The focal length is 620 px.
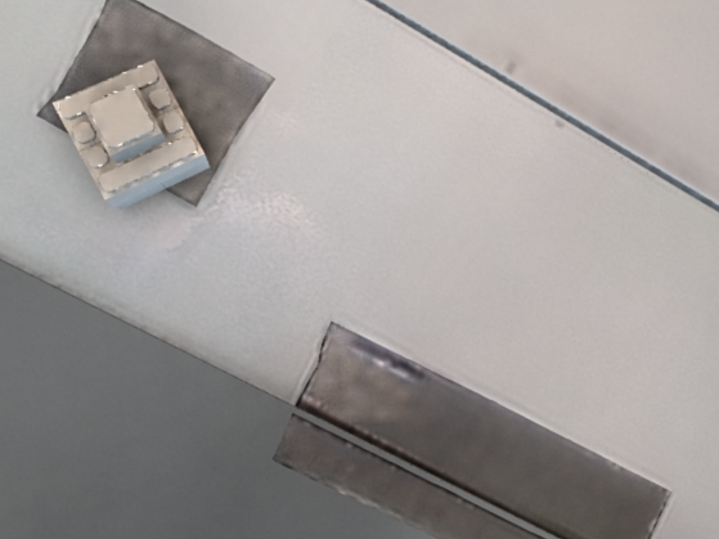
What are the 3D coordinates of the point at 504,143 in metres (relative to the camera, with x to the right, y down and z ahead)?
(0.053, -0.046, 0.225)

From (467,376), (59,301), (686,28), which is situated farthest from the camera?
(686,28)

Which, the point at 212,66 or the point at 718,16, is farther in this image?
the point at 718,16

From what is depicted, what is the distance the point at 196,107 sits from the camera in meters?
0.209

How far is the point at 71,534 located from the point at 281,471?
6.6 cm

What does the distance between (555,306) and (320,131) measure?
105 millimetres

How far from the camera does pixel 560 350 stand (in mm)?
223

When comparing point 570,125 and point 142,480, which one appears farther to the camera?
point 570,125

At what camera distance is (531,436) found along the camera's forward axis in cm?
21.9

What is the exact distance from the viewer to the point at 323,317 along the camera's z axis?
0.694 ft

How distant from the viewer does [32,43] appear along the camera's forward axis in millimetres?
203

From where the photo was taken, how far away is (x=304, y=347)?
210 millimetres

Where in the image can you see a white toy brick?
[121, 116]

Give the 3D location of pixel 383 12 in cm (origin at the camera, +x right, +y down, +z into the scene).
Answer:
(0.9, -9.2, 22.1)

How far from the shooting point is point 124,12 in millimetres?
208

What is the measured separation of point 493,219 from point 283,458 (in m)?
0.110

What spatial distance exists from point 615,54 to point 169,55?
0.163 meters

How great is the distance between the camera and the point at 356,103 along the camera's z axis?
8.57 inches
